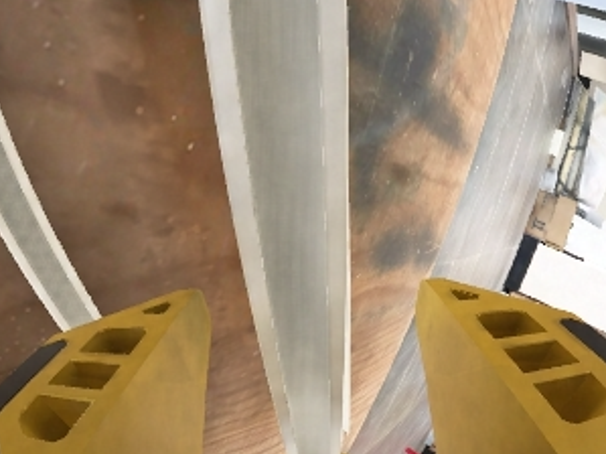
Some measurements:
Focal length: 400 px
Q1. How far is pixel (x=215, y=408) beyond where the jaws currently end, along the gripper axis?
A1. 0.099 m

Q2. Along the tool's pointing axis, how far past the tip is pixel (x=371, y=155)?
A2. 0.264 m

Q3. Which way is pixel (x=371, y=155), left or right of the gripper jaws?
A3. right

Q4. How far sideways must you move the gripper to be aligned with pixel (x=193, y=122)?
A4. left: 0.061 m

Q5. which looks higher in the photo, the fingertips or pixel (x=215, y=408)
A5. the fingertips

